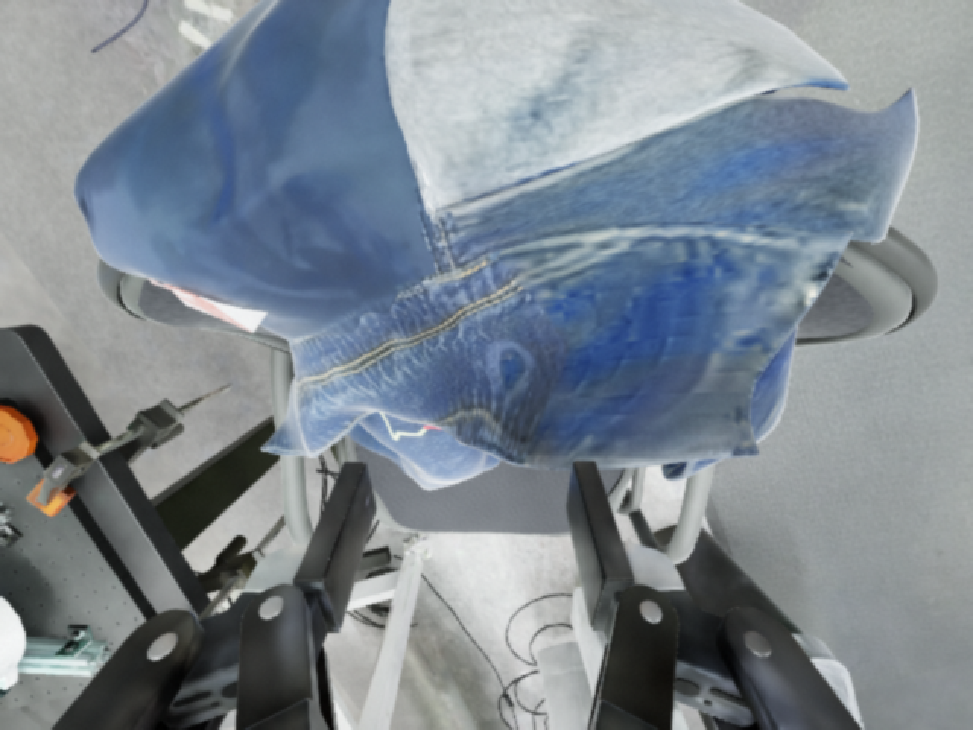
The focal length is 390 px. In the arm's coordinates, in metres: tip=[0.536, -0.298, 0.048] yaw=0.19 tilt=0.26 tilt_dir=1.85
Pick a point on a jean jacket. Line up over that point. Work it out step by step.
Jean jacket: at (627, 279)
Where the gripper would land: (476, 424)
Gap right in the picture ≈ 0.053 m
Gap up in the picture ≈ 0.060 m
Picture right, in the arm's axes = (cos(yaw), sin(yaw)) = (cos(0.19), sin(0.19)) = (0.982, 0.189)
Picture up, in the arm's axes = (-sin(yaw), cos(yaw)) = (-0.189, 0.982)
Move = gap right * picture right + gap up * picture up = 0.053 * (0.982, 0.189) + 0.060 * (-0.189, 0.982) = (0.041, 0.069) m
Target = tip + move = (0.536, -0.298) + (0.041, 0.069) = (0.577, -0.229) m
Length of the move = sqrt(0.041^2 + 0.069^2) = 0.080 m
Lined up before moving (within 0.02 m)? 0.080 >= 0.02, so no
